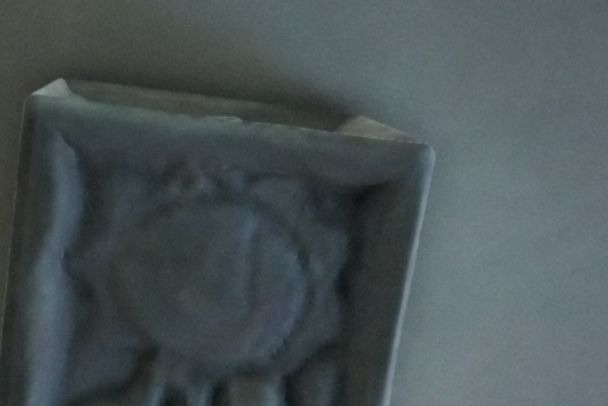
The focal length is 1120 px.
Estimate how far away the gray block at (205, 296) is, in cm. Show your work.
Physical size ≈ 5.4 cm
Endpoints: (6, 275), (404, 318)
Apparent size = √((404 - 6)² + (318 - 275)²) = 400 px
Depth = focal length × physical size / apparent size = 1120 × 5.4 / 400 = 15.1 cm
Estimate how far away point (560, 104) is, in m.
0.201
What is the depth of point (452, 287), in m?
0.208
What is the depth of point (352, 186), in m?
0.151
